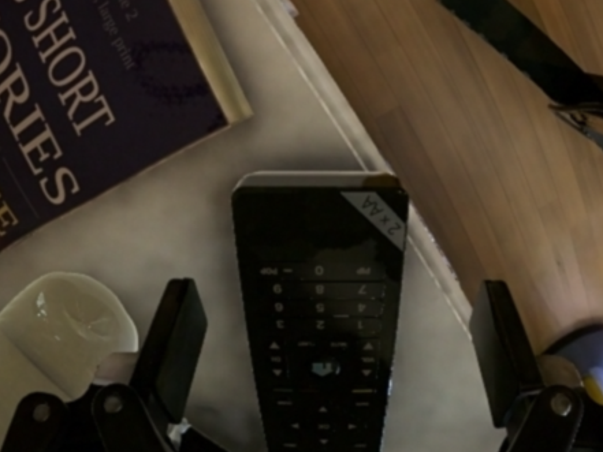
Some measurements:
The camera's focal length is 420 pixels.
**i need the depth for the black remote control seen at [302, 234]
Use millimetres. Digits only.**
129

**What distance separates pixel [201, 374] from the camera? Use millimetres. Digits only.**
197

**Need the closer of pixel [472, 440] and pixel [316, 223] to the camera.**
pixel [316, 223]

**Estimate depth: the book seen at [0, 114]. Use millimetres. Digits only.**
116

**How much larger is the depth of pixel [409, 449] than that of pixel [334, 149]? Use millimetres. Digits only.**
73

